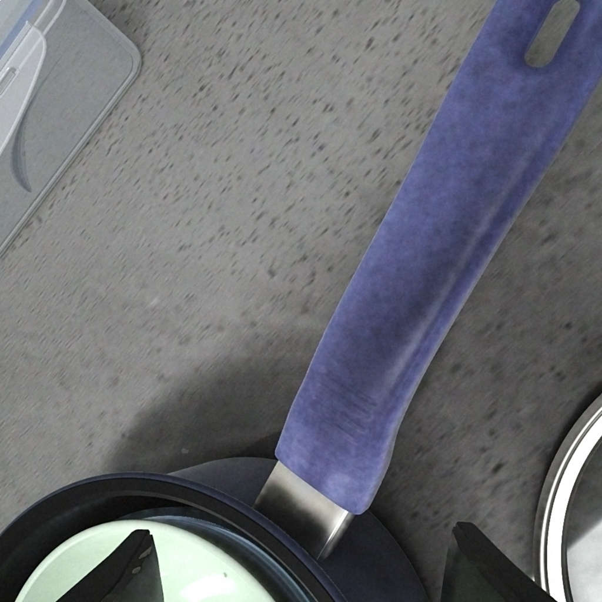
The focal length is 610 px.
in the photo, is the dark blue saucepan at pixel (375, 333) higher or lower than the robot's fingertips Higher.
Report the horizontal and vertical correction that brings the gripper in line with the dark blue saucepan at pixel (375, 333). 1.7 cm right, then 3.1 cm up.
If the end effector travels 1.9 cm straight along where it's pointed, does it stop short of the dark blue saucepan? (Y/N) Y.
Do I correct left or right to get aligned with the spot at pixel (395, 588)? Right.
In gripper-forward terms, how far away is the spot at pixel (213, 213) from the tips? 18.6 cm.
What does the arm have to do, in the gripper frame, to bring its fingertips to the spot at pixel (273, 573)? 1.1 cm left, then 5.2 cm down, then 6.1 cm forward.
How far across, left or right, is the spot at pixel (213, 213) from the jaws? 4.5 cm left.
